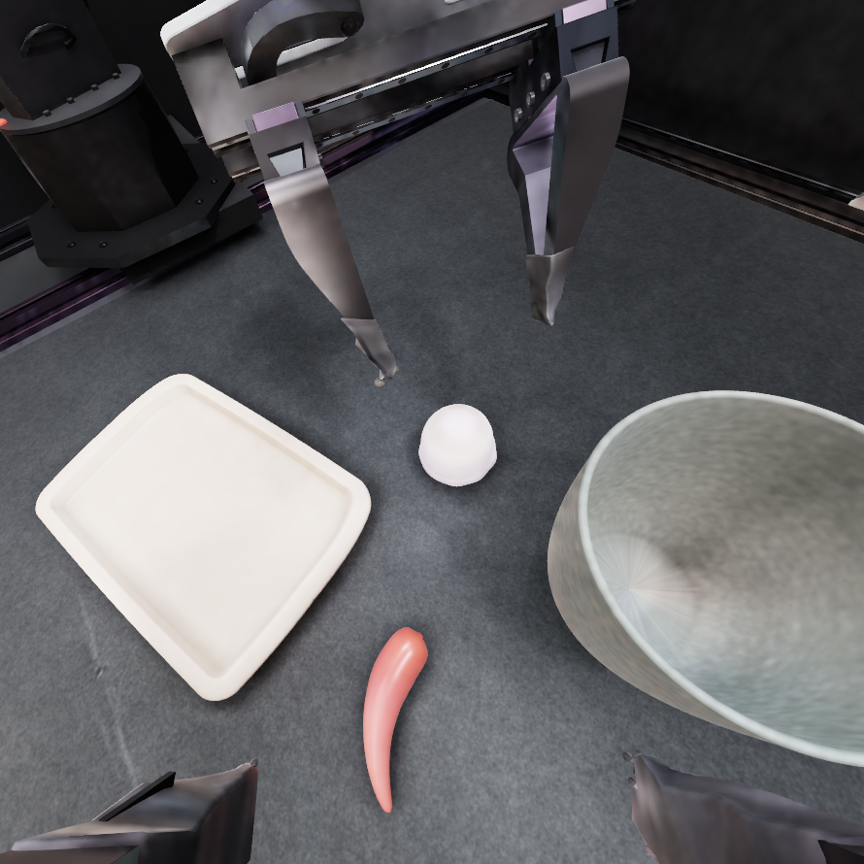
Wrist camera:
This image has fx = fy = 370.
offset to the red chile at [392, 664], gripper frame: Left by 0.5 cm, down by 2.9 cm, forward by 11.4 cm.
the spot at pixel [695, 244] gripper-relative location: Right by 24.0 cm, up by 25.4 cm, forward by 20.8 cm.
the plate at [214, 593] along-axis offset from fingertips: 15.8 cm.
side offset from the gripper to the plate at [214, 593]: Left by 11.0 cm.
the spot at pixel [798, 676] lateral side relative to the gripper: Right.
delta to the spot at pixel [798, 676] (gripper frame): Right by 13.7 cm, down by 1.5 cm, forward by 7.0 cm.
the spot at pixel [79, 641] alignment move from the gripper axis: Left by 19.1 cm, down by 3.5 cm.
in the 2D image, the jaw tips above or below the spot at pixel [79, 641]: Below.
